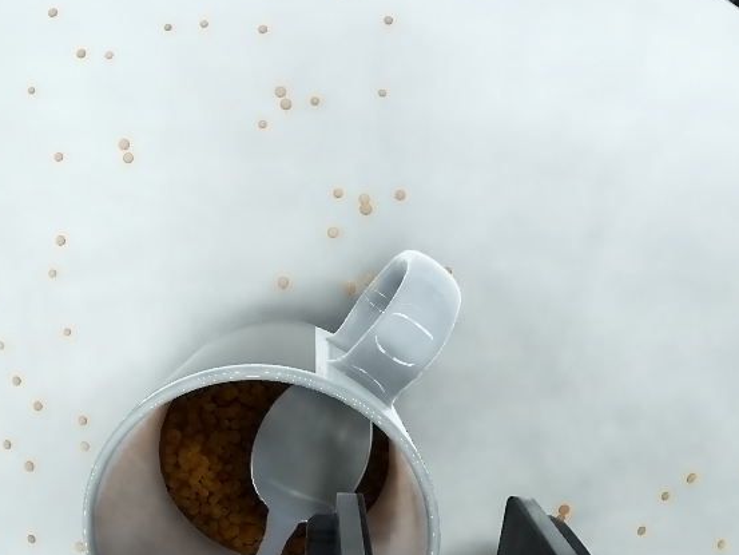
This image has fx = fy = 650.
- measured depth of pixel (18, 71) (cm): 23
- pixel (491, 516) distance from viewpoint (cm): 25
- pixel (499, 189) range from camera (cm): 25
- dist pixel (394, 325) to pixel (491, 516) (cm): 14
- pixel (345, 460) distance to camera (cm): 20
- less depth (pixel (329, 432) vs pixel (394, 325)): pixel (394, 325)
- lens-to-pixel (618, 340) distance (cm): 25
